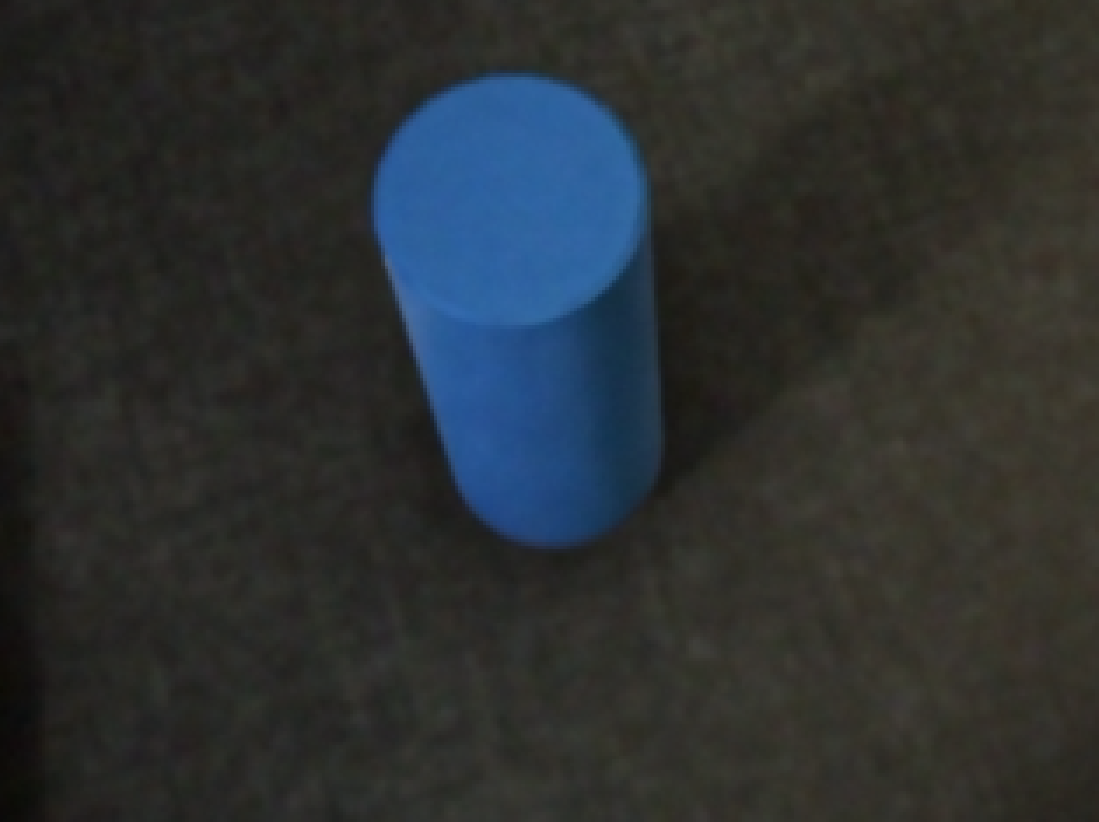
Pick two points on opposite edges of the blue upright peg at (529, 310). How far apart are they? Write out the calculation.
Physical size ~ 1.6 cm
Edges: (406, 318), (654, 303)
Size in pixels = sqrt((654 - 406)**2 + (318 - 303)**2) = 248 px
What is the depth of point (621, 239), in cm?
15.2
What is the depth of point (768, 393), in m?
0.200
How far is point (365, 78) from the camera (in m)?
0.210
